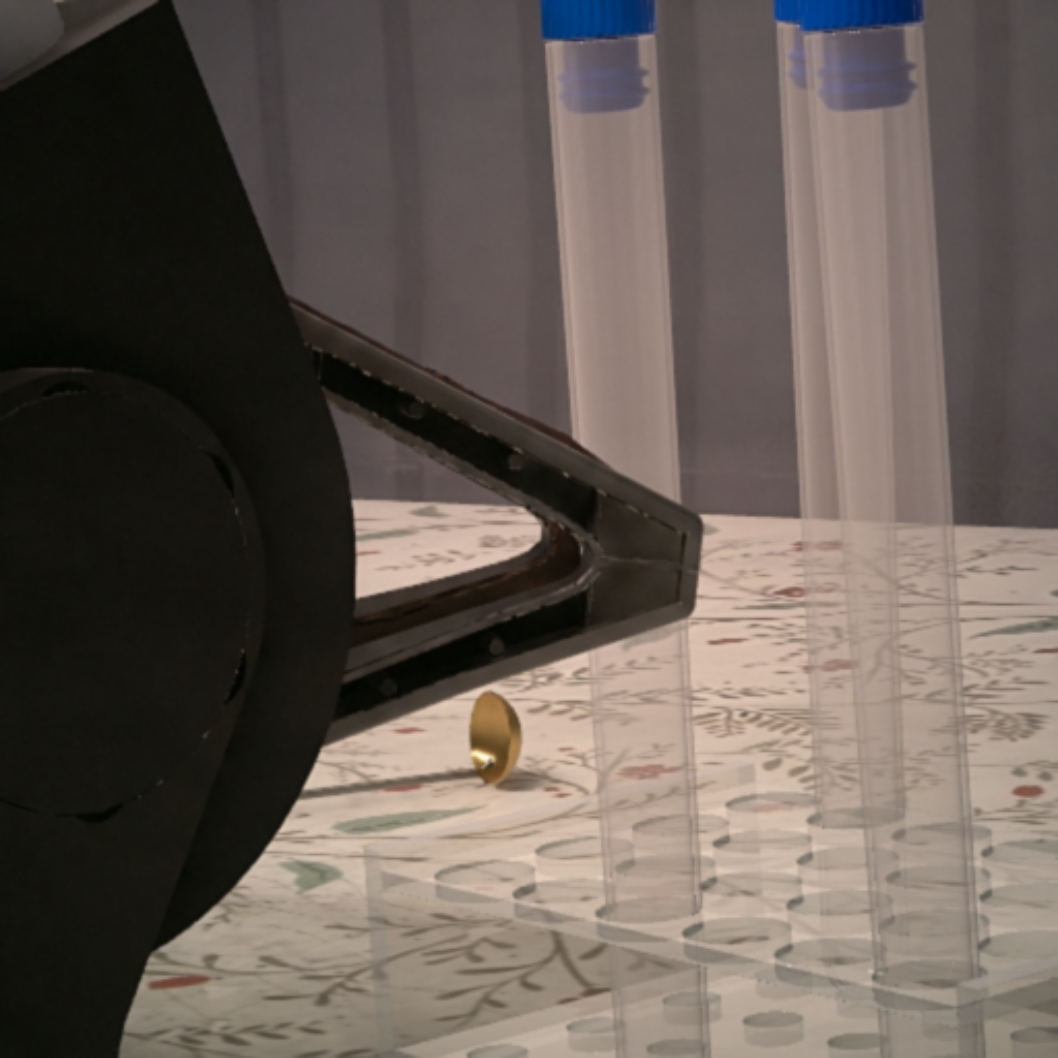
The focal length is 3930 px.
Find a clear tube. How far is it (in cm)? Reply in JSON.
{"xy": [904, 443], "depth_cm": 49.6}
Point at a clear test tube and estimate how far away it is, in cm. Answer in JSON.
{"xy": [620, 393], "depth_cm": 53.7}
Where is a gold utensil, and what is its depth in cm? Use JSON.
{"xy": [505, 751], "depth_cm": 81.7}
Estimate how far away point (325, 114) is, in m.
1.310
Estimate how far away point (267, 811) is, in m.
0.316
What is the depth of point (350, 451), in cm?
131.7
